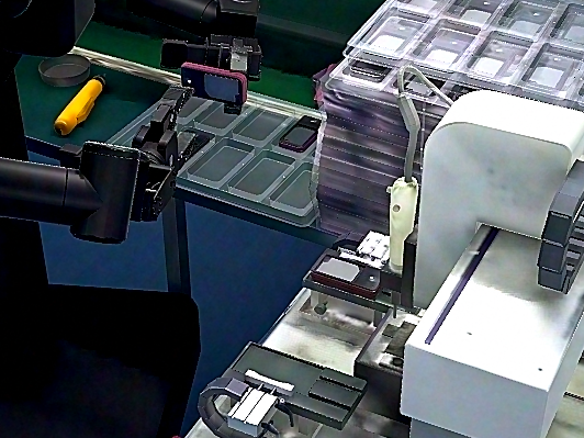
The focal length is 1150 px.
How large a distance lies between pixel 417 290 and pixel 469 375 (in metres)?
0.30

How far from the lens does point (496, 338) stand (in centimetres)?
122.9

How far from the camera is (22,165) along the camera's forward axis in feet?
4.78

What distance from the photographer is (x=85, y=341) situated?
239.9 cm

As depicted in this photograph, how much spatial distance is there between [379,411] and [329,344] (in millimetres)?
162

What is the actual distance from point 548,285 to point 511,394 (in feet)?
0.46

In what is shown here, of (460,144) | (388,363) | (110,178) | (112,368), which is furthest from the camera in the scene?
(112,368)

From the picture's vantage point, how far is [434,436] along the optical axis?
4.217 ft

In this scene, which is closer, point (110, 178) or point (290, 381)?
point (110, 178)

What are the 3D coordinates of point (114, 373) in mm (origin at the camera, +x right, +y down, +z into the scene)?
(-355, 310, 2323)

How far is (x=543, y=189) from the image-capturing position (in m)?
1.32

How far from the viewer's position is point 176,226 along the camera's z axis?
2599 mm

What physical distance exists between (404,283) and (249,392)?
9.89 inches

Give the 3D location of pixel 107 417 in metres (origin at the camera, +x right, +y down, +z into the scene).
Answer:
(-0.355, 0.381, 2.227)

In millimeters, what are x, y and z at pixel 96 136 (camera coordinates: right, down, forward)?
(-375, -158, 2210)

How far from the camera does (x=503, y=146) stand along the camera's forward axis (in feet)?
4.33

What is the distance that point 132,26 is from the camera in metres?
2.63

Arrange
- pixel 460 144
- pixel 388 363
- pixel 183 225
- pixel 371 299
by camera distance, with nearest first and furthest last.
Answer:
1. pixel 460 144
2. pixel 388 363
3. pixel 371 299
4. pixel 183 225

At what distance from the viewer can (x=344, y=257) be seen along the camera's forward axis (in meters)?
1.77

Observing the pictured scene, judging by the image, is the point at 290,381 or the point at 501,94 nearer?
the point at 501,94

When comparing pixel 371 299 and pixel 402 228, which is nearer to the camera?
pixel 402 228

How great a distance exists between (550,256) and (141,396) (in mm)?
1227

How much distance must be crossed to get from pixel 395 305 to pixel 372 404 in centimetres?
14.5
